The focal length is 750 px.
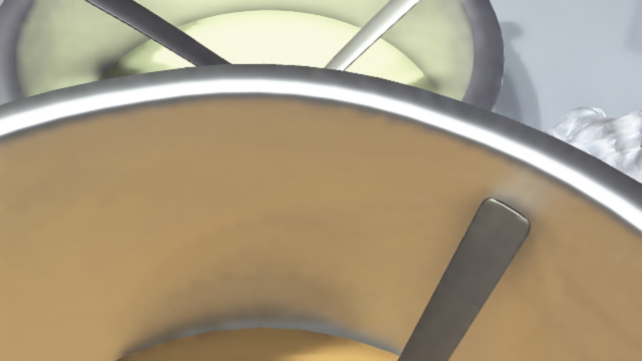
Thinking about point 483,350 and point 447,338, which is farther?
point 483,350

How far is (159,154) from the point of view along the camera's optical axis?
263 millimetres

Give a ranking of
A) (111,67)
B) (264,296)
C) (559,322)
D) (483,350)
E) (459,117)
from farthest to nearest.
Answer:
1. (111,67)
2. (264,296)
3. (483,350)
4. (559,322)
5. (459,117)

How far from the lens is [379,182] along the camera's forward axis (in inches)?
10.37

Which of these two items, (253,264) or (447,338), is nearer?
(447,338)

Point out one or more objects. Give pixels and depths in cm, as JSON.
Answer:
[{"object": "dark grey utensil", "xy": [138, 14], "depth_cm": 44.0}]

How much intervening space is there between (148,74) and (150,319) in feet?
0.45

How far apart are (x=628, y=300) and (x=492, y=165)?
0.184 feet

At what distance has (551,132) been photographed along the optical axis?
0.37 meters

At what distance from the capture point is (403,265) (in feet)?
0.98

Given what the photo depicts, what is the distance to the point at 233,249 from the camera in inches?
12.39

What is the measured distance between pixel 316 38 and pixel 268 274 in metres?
0.24

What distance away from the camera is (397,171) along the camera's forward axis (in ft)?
0.84

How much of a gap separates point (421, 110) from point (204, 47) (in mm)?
248

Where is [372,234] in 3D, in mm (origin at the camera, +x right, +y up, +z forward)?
(20, -21, 291)

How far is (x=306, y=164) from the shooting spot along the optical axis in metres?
0.27

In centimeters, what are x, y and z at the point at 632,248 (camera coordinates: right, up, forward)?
(8.7, -1.9, 20.8)

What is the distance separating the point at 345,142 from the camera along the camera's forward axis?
0.25 metres
